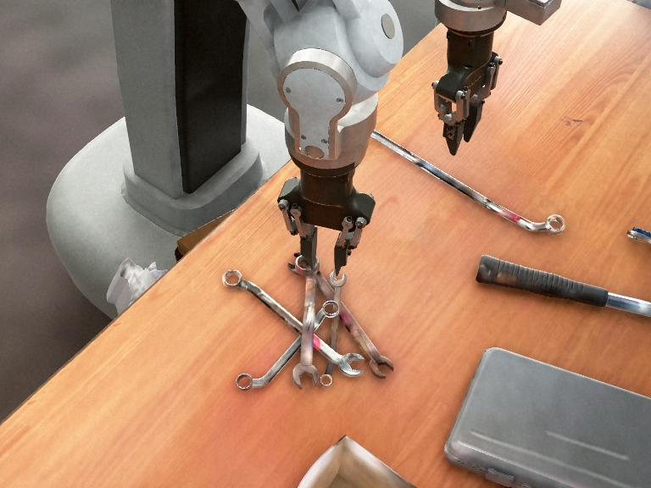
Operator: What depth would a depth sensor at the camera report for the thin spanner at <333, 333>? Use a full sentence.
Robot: The thin spanner at <333, 333> has a depth from the camera of 83.2 centimeters.
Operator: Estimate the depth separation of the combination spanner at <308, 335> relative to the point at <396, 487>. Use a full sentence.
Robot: The combination spanner at <308, 335> is more remote from the camera than the point at <396, 487> by 12.9 centimeters.
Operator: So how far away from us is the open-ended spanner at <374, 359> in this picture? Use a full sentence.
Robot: The z-distance from the camera to the open-ended spanner at <374, 359> is 81.6 centimeters.
